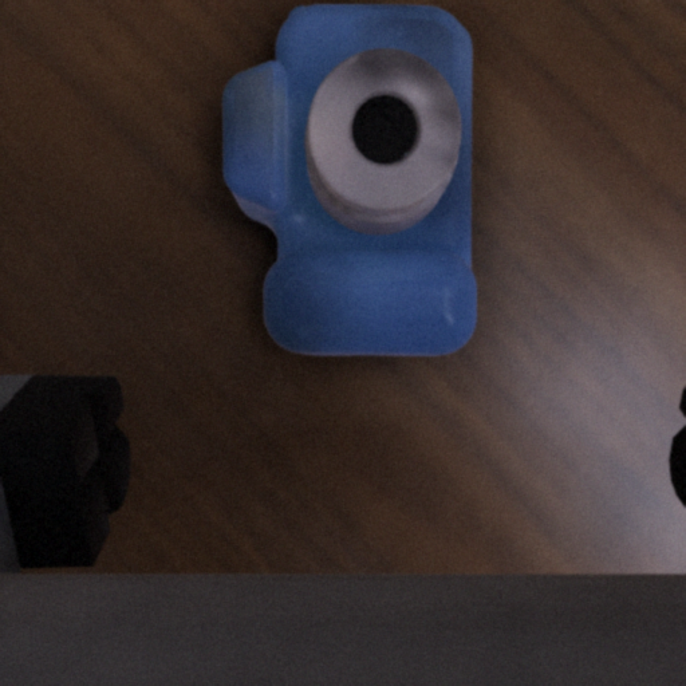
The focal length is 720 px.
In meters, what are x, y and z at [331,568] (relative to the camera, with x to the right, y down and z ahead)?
(-0.003, 0.053, 0.169)

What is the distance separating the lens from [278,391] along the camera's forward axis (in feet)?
0.554

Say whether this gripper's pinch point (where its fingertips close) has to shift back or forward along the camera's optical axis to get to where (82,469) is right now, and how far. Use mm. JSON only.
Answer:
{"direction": "back", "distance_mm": 17}

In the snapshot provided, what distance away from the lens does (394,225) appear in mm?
139

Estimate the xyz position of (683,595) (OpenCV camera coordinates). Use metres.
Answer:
(0.020, 0.015, 0.042)

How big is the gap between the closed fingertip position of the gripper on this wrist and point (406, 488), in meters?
0.077

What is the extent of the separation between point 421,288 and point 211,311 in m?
0.054

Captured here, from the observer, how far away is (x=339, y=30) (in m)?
0.149

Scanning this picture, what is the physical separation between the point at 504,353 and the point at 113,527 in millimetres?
100

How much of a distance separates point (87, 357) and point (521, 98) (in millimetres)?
118

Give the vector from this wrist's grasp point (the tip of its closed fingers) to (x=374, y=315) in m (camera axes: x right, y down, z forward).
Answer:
(-0.002, -0.015, 0.043)

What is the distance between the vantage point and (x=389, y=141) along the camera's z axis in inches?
4.98

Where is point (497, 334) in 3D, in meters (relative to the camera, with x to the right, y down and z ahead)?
(0.036, -0.002, 0.169)

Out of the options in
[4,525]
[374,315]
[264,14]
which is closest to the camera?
[4,525]

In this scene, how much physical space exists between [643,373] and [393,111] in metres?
0.088

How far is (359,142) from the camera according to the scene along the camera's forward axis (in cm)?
12.7

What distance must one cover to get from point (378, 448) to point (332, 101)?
0.080 m

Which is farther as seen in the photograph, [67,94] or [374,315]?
[67,94]

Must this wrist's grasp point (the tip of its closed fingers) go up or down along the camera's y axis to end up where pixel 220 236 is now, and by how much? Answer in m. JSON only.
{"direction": "up", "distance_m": 0.035}

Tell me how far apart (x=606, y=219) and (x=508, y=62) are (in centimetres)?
4.3

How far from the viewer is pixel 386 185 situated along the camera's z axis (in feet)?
0.415

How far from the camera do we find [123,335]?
0.169m

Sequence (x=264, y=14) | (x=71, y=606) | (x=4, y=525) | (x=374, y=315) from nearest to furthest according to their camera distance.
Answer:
1. (x=71, y=606)
2. (x=4, y=525)
3. (x=374, y=315)
4. (x=264, y=14)

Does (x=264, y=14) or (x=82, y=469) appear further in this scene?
(x=264, y=14)

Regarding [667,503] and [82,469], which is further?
[667,503]

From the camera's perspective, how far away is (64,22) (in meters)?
0.168

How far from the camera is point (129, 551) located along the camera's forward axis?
169mm
